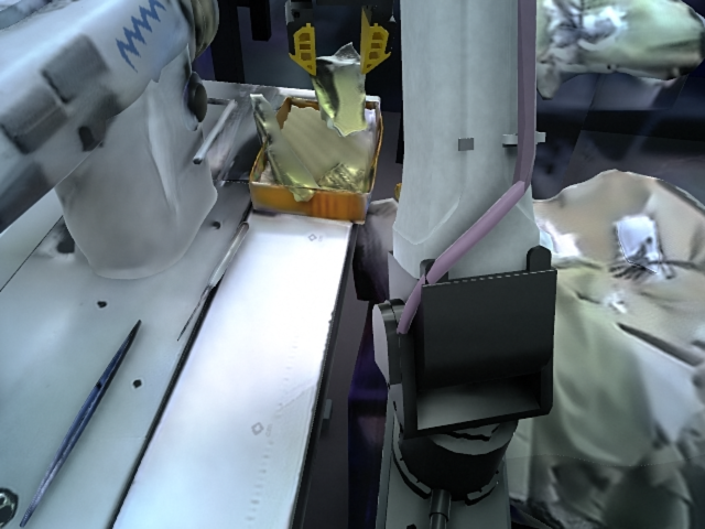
Depth estimate for the dark round dial at (x=193, y=103), please. Answer in mm.
=> 479
camera to pixel (x=492, y=92) distance pls
Answer in mm.
=> 228
How far from the camera would you say the grey metal bar at (x=230, y=105) is in mm?
=> 523
distance from camera to the cardboard box at (x=359, y=203) in mm?
=> 528
